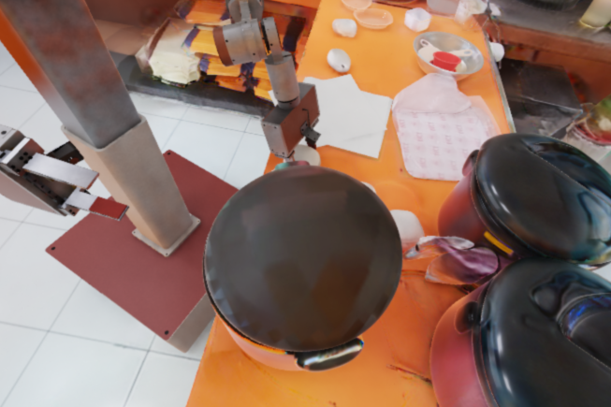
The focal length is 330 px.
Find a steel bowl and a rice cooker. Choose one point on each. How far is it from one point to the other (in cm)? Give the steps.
Steel bowl: at (474, 61), depth ~ 109.9 cm
Rice cooker: at (329, 235), depth ~ 42.0 cm
Difference in the image plane ~ 66.5 cm
Depth difference = 109.9 - 42.0 = 67.9 cm
Distance = sqrt(difference in the image plane**2 + depth difference**2) = sqrt(66.5**2 + 67.9**2) = 95.0 cm
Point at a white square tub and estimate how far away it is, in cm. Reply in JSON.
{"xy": [414, 16], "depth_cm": 130.3}
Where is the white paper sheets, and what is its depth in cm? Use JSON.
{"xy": [362, 120], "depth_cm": 92.9}
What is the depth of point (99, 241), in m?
1.196
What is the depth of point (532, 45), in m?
1.463
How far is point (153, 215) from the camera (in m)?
1.032
